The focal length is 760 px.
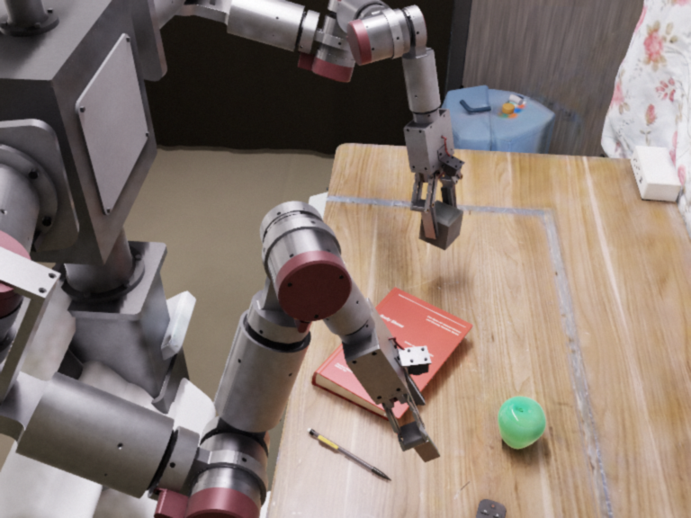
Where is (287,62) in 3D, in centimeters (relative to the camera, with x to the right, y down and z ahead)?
(-22.7, -76.8, 296.7)

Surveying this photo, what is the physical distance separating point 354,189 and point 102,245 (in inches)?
28.50

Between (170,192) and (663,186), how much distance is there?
202.8 cm

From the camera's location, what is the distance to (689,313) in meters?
1.357

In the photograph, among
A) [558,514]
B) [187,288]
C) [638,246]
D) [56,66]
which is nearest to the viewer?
[56,66]

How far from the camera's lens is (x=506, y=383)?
1239mm

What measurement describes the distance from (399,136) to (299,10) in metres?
1.828

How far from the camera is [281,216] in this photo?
2.317ft

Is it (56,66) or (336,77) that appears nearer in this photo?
(56,66)

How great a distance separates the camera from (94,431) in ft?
2.297

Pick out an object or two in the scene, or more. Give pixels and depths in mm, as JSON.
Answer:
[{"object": "mechanical pencil", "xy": [353, 456], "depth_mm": 1127}, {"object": "white power outlet box", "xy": [658, 187], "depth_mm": 1576}]

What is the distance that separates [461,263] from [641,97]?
2.035ft

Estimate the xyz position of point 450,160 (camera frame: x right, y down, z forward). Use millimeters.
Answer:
(172, -162, 1249)

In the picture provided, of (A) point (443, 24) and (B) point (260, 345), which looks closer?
(B) point (260, 345)

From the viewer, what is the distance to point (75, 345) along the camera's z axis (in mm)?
1237

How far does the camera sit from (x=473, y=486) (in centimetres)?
109.8

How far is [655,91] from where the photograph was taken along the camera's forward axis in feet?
5.434

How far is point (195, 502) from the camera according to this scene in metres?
0.711
